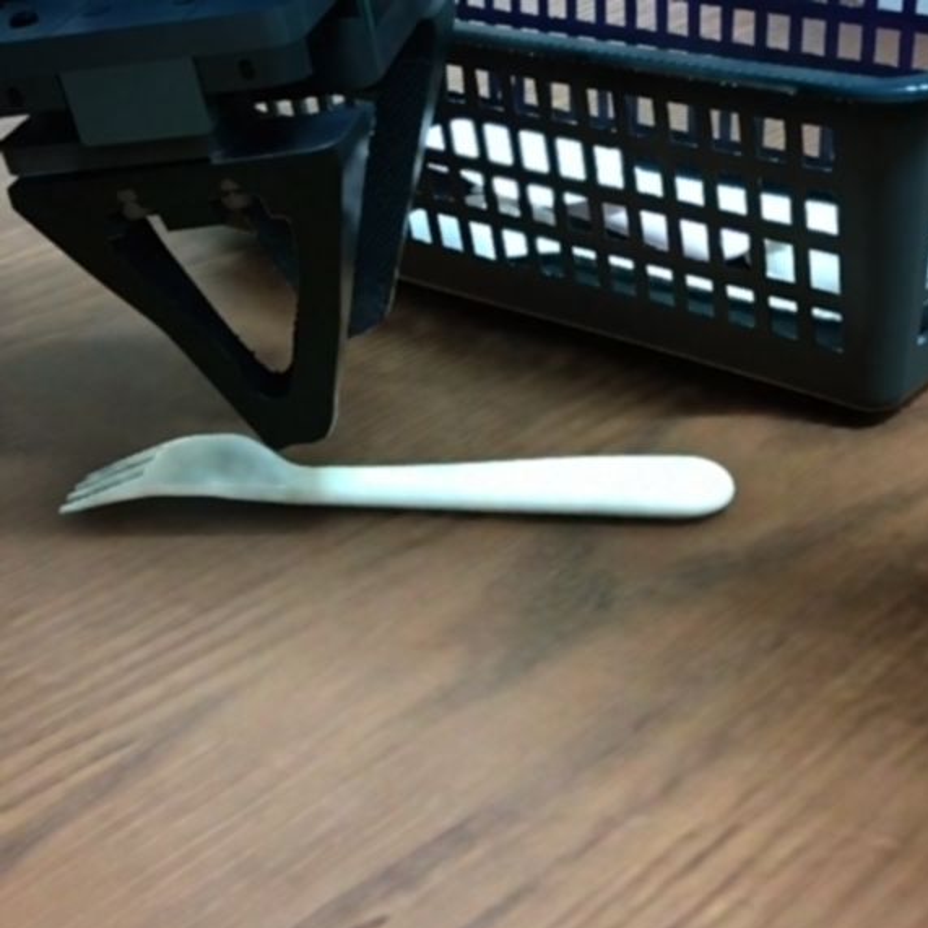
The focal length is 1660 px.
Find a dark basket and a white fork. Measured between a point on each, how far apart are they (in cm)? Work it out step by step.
Dark basket: at (899, 155), depth: about 35.0 cm
White fork: at (649, 488), depth: about 36.9 cm
Difference across the image: about 8.7 cm
Depth difference = 36.9 - 35.0 = 1.9 cm
Distance = sqrt(difference across the image^2 + depth difference^2) = sqrt(8.7^2 + 1.9^2) = 8.9 cm
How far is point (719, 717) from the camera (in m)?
0.312
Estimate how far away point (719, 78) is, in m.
0.359
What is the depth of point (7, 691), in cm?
34.3
